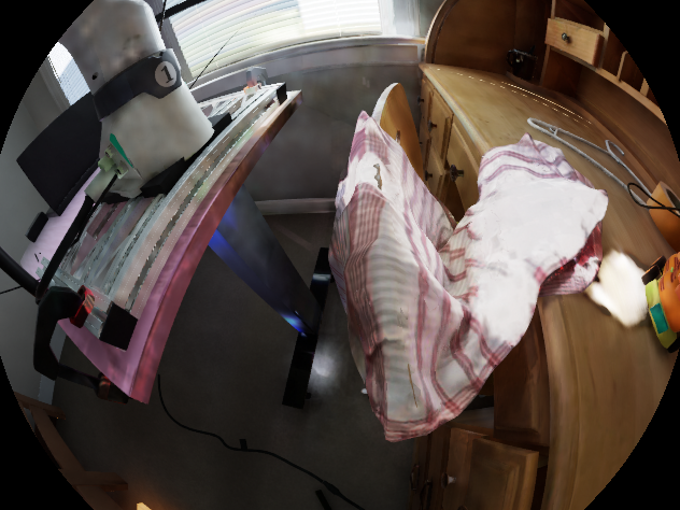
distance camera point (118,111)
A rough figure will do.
roughly 16 cm
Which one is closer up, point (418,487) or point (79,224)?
point (79,224)
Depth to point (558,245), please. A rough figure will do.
roughly 14 cm
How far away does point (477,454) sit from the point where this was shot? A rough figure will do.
roughly 19 cm
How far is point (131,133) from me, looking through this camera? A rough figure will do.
roughly 18 cm
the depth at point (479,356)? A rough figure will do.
roughly 15 cm
